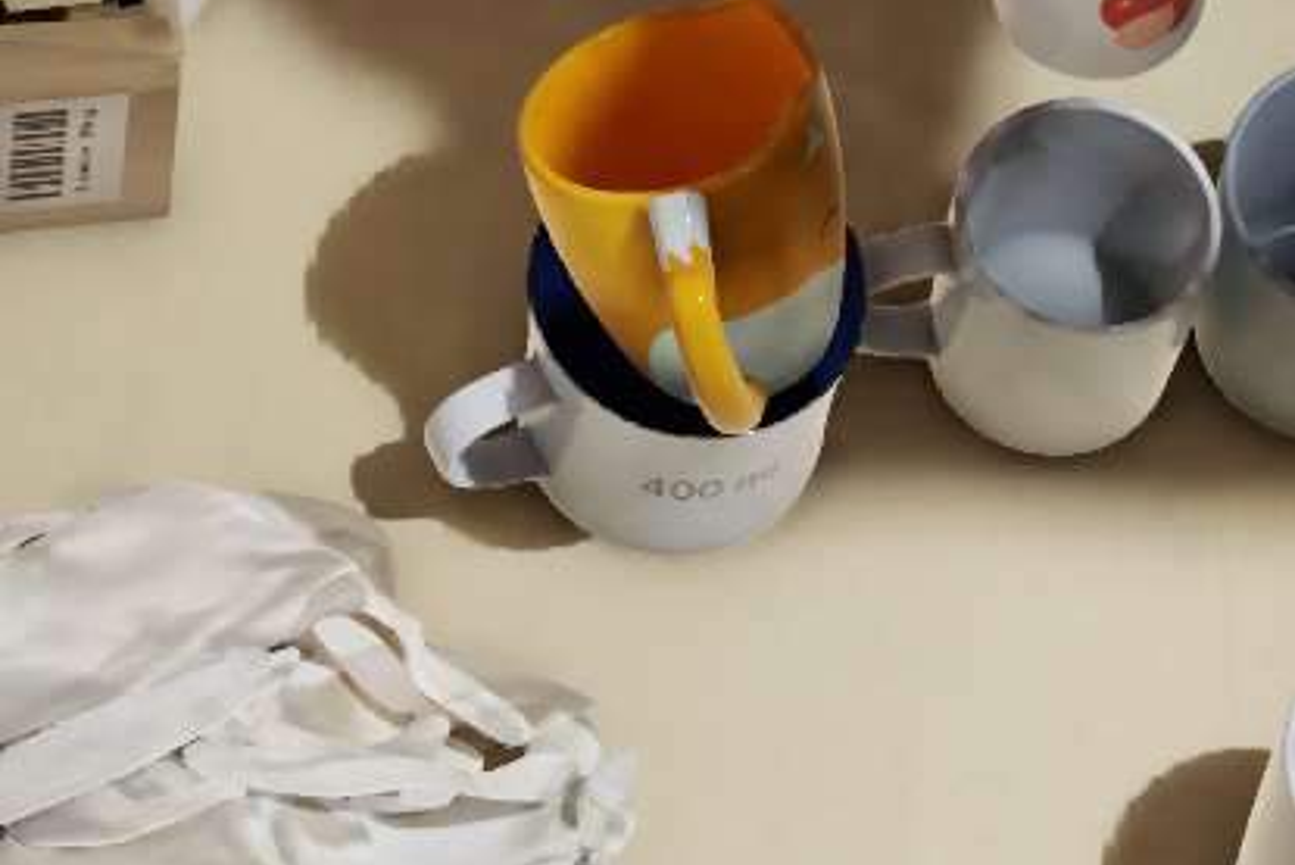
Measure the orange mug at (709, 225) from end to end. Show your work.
Actual span ≈ 11.4 cm
Edges: (639, 15), (767, 400)
Span in pixels = sqrt((767 - 639)^2 + (400 - 15)^2) = 406 px
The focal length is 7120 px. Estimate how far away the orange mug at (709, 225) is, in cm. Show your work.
Distance from the camera = focal length * actual span / span in pixels = 7120 * 11.4 / 406 = 199.9 cm
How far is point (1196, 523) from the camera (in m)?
2.09
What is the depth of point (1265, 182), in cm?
210.5
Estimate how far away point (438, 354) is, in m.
2.08
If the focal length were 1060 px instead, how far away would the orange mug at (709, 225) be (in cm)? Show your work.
Distance from the camera = focal length * actual span / span in pixels = 1060 * 11.4 / 406 = 29.8 cm
